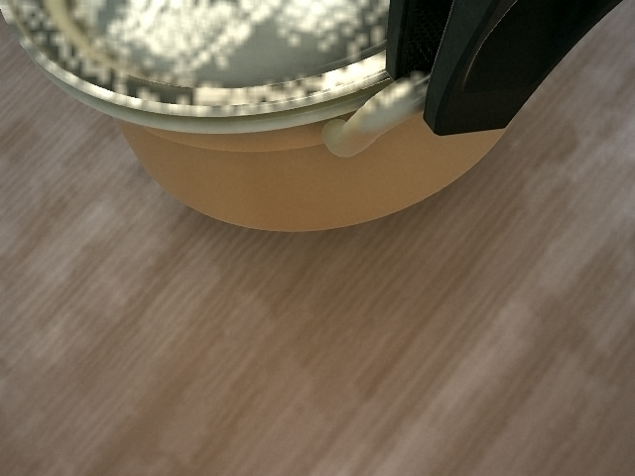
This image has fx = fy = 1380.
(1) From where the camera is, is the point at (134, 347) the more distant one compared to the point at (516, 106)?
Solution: yes
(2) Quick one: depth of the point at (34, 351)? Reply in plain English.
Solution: Depth: 43.5 centimetres.
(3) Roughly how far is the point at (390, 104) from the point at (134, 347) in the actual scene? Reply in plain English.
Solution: Approximately 15.4 centimetres.
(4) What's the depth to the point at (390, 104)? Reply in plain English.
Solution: 30.8 centimetres, roughly.
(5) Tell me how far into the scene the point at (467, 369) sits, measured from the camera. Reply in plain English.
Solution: Its depth is about 39.7 centimetres.
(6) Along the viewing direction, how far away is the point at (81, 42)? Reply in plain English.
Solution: Looks like 37.2 centimetres.
